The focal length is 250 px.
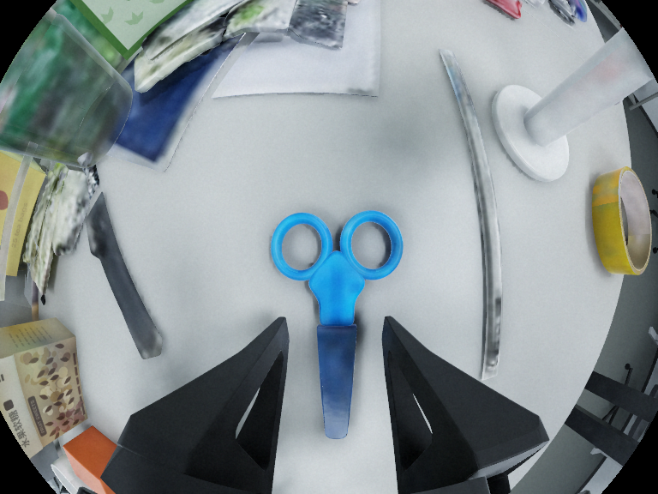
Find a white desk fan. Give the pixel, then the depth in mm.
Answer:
(539,149), 115 mm

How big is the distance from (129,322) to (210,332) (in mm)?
64

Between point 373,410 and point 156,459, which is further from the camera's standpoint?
point 373,410

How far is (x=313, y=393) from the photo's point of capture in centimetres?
12.3

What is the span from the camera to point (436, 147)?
12.5 cm

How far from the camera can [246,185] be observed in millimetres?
127

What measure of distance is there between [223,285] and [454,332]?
128mm

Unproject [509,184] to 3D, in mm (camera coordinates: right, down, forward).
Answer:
(110, -38, 124)

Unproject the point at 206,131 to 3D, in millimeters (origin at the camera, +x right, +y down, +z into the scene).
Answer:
(-74, -69, 129)

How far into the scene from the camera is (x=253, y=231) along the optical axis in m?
0.126

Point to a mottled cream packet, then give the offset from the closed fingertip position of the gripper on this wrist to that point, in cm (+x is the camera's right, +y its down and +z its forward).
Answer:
(151, 70), offset (-11.9, -15.0, 0.2)

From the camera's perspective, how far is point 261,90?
126mm

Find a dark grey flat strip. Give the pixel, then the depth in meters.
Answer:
[144, 326], 0.124 meters

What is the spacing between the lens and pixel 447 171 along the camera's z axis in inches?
4.92

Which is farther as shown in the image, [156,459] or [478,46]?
[478,46]

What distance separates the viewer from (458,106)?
0.123 m

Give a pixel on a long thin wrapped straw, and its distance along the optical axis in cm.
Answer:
[474, 135], 11.9 cm

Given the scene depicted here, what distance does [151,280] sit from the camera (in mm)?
127

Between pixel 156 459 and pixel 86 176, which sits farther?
pixel 86 176

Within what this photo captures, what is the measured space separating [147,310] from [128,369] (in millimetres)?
56

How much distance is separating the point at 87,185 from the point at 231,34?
0.503 ft

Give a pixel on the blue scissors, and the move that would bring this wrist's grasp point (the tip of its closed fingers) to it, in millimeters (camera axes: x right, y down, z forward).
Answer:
(343, 279), offset (4, -20, 11)
